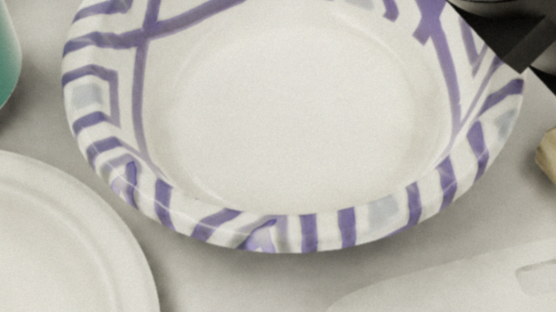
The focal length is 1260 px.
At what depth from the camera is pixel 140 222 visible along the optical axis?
413 millimetres

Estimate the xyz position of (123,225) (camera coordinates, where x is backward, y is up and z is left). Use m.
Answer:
(-0.393, -0.022, 0.048)

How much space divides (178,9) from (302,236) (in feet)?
0.396

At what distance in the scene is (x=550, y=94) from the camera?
436mm

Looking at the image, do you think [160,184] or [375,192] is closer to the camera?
[160,184]

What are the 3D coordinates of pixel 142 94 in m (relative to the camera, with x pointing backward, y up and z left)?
(-0.430, 0.021, 0.046)

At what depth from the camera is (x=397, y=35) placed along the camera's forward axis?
448mm

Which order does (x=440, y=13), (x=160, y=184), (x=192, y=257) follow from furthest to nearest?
(x=440, y=13)
(x=192, y=257)
(x=160, y=184)

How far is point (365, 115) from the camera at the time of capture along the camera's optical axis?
43.0cm

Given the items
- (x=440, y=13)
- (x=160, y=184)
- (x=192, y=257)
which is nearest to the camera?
(x=160, y=184)

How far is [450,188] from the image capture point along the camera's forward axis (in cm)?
36.9

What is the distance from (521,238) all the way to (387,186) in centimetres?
4.6

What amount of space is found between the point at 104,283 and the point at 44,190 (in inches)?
1.57

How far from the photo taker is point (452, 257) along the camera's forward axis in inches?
15.71

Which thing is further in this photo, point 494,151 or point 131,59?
point 131,59

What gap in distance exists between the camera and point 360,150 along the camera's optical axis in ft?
1.382

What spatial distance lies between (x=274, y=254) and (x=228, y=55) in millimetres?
84

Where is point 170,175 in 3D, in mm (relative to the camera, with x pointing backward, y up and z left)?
(-415, -6, 36)

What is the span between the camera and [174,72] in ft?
1.458

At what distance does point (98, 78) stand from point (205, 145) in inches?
1.76

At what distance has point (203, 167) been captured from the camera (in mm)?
421

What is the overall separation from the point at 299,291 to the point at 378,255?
0.028 metres

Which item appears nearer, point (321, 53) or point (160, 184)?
point (160, 184)
